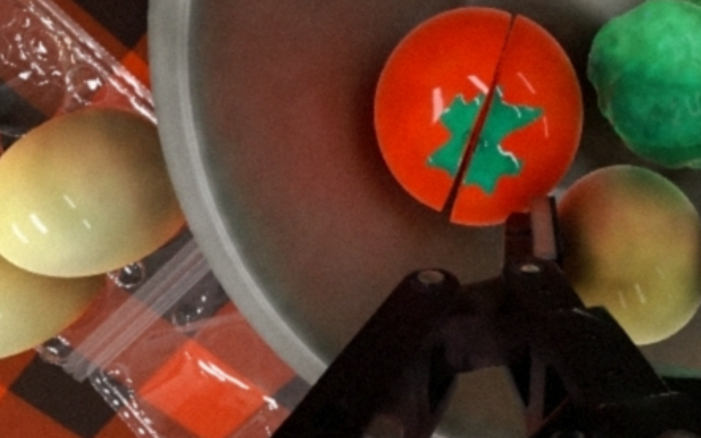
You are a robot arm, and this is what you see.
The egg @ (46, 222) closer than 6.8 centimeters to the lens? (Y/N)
N
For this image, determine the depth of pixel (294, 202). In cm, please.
I'd say 16.4 centimeters.
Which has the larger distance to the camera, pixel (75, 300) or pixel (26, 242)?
Pixel (75, 300), it's more distant.
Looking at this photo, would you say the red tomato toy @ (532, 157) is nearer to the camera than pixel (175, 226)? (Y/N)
Y
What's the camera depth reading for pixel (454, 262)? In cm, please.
Pixel (454, 262) sits about 19.2 centimeters away.
